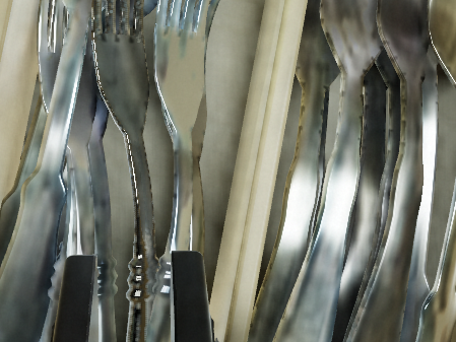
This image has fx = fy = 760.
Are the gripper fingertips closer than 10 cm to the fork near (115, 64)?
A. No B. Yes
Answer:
B
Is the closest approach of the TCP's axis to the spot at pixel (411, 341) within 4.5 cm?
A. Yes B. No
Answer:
B
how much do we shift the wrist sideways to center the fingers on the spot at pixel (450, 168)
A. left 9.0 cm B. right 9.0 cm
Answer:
B
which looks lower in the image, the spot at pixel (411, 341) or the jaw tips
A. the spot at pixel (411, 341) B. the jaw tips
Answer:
A
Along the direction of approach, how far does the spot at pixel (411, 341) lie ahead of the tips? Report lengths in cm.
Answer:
2.2 cm
